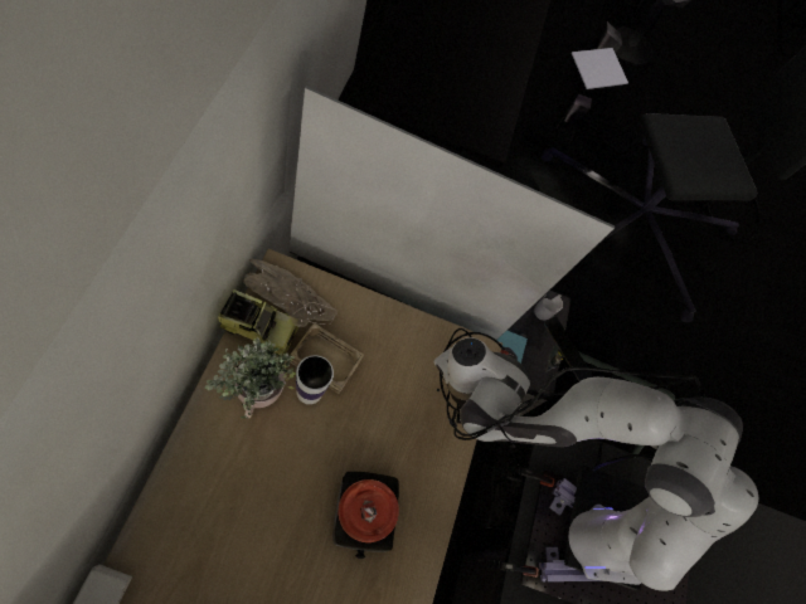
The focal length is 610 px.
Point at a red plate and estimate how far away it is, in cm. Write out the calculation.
Pixel: (370, 534)
Edge pixels: (368, 479), (368, 542)
Span in the image = 542 - 479 = 63 px
True span: about 13.9 cm
Depth = focal length * true span / span in the image = 610 * 13.9 / 63 = 134.6 cm
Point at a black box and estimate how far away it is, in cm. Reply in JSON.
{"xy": [350, 477], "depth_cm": 147.4}
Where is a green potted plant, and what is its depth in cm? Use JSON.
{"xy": [266, 371], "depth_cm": 146.9}
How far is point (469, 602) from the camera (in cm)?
216.4
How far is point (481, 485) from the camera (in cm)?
235.0
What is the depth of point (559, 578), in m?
1.54
